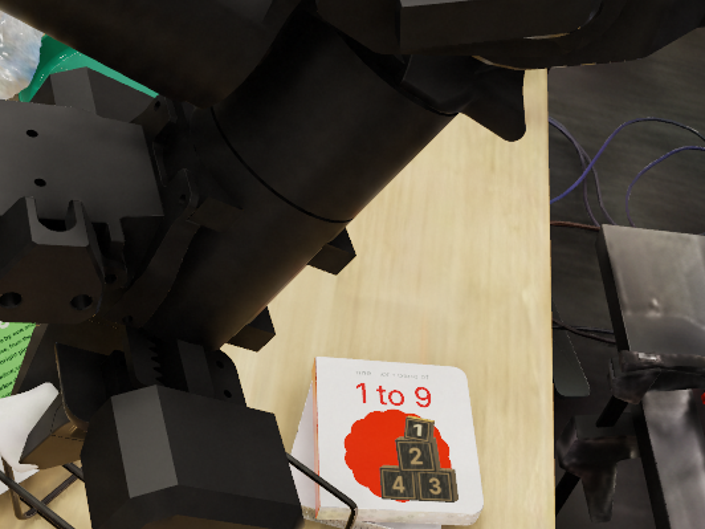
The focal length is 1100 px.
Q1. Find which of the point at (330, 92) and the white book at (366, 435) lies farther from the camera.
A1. white book at (366, 435)

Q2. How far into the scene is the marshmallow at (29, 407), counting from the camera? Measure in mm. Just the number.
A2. 388

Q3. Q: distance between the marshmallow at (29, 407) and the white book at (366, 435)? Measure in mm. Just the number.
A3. 246

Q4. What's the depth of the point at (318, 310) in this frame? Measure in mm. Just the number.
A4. 689

